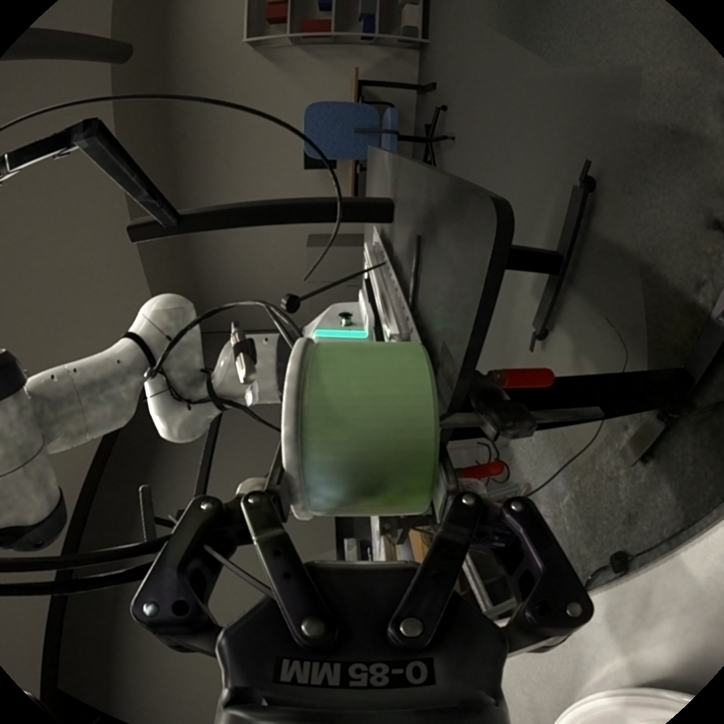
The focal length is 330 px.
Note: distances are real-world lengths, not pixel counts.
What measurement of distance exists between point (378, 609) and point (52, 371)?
0.45m

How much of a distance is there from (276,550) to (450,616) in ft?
0.18

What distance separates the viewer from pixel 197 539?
3.57 inches

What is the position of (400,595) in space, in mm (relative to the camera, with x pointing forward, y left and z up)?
(78, -11, -69)

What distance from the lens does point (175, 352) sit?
43.4cm

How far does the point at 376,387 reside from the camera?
5.58 inches

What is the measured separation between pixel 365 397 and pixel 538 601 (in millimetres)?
103

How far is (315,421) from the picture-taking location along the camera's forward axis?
13.5cm

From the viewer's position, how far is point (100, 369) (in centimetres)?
33.2

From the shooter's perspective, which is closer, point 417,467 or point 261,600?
point 261,600

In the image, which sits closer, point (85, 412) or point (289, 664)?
point (289, 664)

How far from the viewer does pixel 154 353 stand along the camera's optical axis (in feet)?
1.31

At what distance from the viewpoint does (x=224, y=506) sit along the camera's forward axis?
109mm

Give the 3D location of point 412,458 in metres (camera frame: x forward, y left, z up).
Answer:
(0.134, -0.021, -0.041)

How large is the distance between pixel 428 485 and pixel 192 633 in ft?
0.37

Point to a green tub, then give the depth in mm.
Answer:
(374, 391), 141 mm

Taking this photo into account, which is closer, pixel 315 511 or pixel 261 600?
pixel 261 600

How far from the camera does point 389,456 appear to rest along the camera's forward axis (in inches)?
5.26
